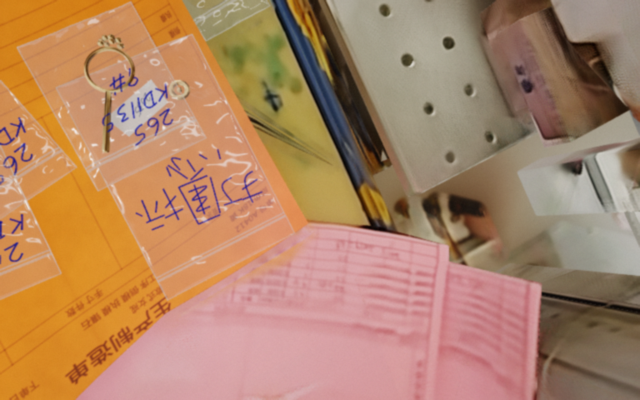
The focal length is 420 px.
**Tell me the distance between the clear ring bag at [27, 140] and the gold ring at [109, 97]. Answer in a sentence.**
The Euclidean distance from the clear ring bag at [27, 140] to the gold ring at [109, 97] measures 0.037 m.

**What's the z-distance of the clear ring bag at [27, 140] from the camera? Answer in a sentence.**
Along the camera's viewing axis, the clear ring bag at [27, 140] is 0.174 m out.

**depth of pixel [357, 164]
Answer in a sentence.**
Along the camera's viewing axis, pixel [357, 164] is 0.218 m out.

**how far apart pixel [194, 326] and pixel [42, 393]
Answer in a sentence.**
The estimated distance from pixel [42, 393] to pixel [194, 326] is 0.062 m.

**Along the viewing direction, how far away is the gold ring at [109, 97]? Answer in a sentence.**
The depth of the gold ring at [109, 97] is 0.179 m.

**Depth estimate for pixel [194, 326], please. Answer in a sentence.**
Along the camera's viewing axis, pixel [194, 326] is 0.193 m out.

**For the log: distance between pixel [217, 291] and pixel [374, 368]? Answer in a sentence.**
In the real scene, pixel [217, 291] and pixel [374, 368] are separated by 0.084 m, point to point.

**What depth would a depth sensor at the camera report for pixel [217, 291]? Answer in a sentence.**
From the lens, pixel [217, 291] is about 0.197 m away.

